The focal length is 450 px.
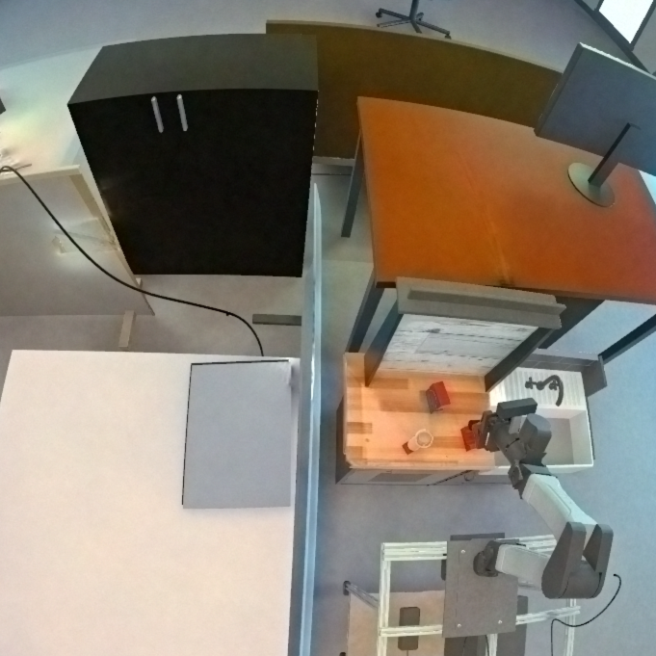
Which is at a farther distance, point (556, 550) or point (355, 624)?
point (355, 624)

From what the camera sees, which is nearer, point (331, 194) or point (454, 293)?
point (454, 293)

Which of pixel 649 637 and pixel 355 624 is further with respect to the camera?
pixel 649 637

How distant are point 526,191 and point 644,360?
1.332m

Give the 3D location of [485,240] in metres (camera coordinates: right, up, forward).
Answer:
(0.426, 0.244, 1.159)

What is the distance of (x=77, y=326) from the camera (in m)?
1.682

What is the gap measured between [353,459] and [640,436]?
161.2 cm

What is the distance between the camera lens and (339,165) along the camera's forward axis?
2.219 metres

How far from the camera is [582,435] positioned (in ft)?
3.835

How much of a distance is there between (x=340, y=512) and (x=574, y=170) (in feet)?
4.808

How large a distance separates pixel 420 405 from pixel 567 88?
0.998 meters

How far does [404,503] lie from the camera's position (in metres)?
1.513

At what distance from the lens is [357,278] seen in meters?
1.910

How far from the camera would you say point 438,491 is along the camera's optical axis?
1544mm

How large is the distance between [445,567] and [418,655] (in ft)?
1.771

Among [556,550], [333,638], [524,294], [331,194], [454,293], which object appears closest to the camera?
[556,550]

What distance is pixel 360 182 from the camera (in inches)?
66.47

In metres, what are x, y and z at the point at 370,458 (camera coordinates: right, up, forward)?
(0.105, -0.309, 1.041)

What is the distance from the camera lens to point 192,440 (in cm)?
83.9

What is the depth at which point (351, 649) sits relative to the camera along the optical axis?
1.121m

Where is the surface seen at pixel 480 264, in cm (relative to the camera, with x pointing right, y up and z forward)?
(39.5, 17.1, 111.9)

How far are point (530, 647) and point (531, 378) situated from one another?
1097mm

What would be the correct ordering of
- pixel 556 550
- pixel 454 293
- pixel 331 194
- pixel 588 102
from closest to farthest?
pixel 556 550 → pixel 454 293 → pixel 588 102 → pixel 331 194
